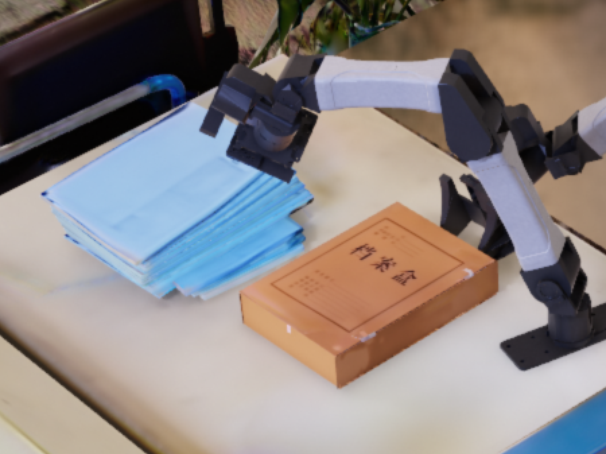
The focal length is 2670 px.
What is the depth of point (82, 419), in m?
3.615
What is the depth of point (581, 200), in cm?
410.0
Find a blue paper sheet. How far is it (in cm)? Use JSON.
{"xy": [214, 252], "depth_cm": 399.6}
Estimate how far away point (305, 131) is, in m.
3.820
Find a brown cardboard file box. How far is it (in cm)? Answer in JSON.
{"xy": [311, 287], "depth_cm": 386.7}
